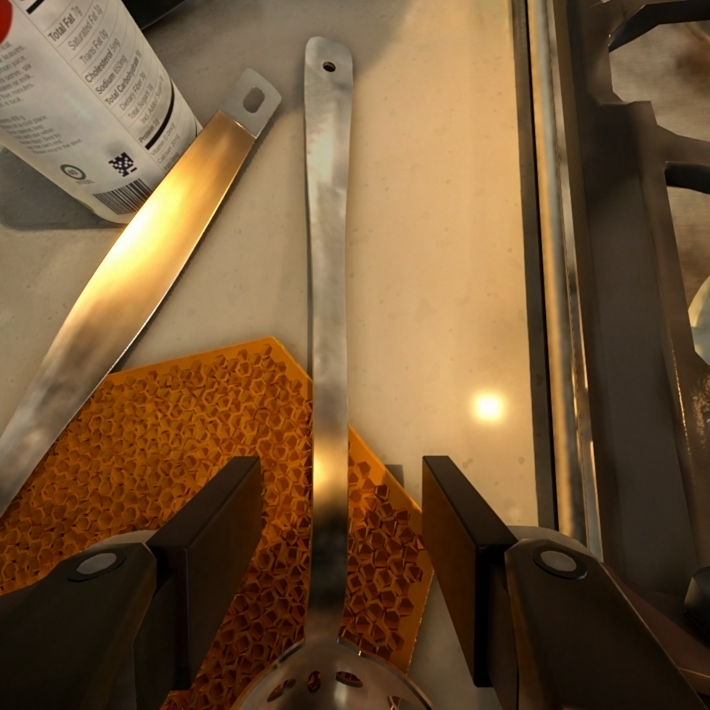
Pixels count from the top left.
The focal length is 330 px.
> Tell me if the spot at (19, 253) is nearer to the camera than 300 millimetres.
yes
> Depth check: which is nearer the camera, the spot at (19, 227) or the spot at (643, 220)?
The spot at (643, 220) is closest.
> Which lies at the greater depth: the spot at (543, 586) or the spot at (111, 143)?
The spot at (111, 143).
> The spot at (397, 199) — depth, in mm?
Maybe 153 millimetres.
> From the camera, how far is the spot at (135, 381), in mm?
Its depth is about 140 millimetres.
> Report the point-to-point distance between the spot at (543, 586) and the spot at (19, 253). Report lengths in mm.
I get 258 millimetres.
